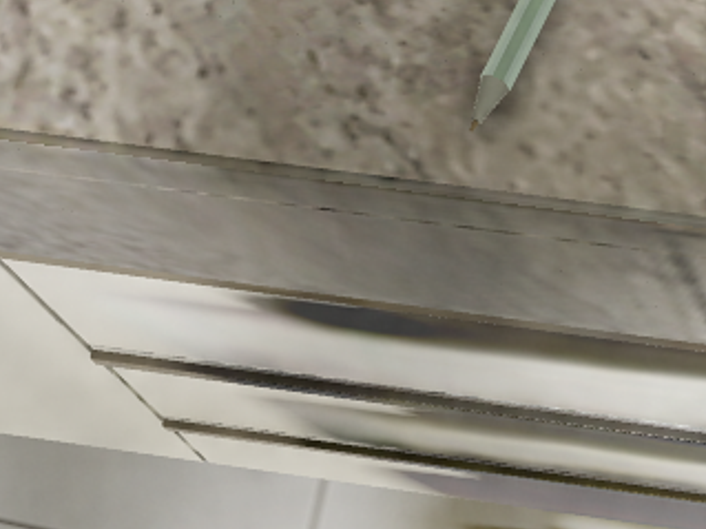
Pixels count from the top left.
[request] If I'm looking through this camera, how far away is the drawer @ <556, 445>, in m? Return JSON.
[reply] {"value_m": 0.585}
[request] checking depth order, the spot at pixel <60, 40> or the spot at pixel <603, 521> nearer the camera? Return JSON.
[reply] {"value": "spot at pixel <60, 40>"}
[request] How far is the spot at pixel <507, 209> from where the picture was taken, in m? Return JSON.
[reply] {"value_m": 0.297}
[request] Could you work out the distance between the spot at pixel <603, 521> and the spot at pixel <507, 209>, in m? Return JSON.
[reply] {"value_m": 0.920}
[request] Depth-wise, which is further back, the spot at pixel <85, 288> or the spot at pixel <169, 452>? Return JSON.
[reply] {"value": "spot at pixel <169, 452>"}
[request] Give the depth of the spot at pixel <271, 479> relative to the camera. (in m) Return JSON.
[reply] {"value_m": 1.192}
